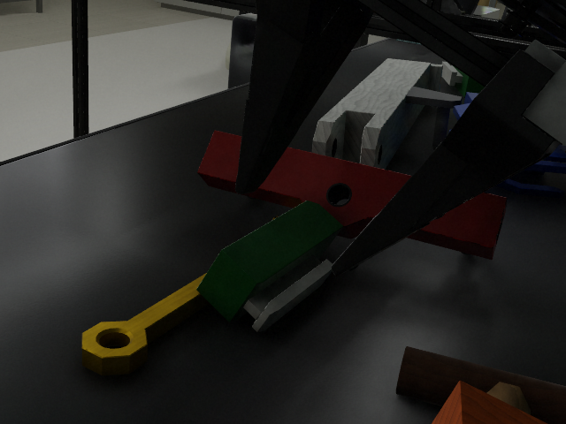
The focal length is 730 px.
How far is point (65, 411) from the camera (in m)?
0.207
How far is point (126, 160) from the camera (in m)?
0.396
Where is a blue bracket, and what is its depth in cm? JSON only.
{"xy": [542, 191], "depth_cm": 40.6}
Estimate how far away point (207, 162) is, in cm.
32.6
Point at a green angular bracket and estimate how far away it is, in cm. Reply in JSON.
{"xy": [248, 265], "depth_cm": 24.9}
